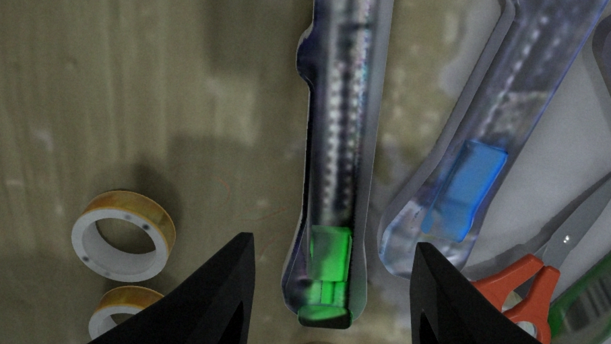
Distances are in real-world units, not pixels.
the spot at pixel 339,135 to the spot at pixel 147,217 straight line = 76 mm
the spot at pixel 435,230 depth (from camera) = 175 mm
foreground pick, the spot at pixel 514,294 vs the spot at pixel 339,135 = The spot at pixel 339,135
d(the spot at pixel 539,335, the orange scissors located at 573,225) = 47 mm
